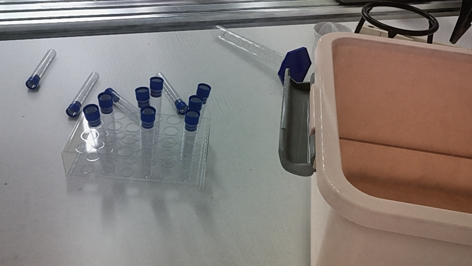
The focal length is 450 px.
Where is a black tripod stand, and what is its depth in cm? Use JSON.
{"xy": [421, 33], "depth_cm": 45.3}
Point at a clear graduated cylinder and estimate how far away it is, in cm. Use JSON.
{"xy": [300, 65], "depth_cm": 58.0}
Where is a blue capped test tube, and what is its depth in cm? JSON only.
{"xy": [178, 99], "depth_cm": 52.0}
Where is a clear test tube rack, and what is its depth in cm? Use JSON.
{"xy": [161, 139], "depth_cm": 42.8}
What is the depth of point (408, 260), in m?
0.26
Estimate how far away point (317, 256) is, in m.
0.30
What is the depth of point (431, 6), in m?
0.85
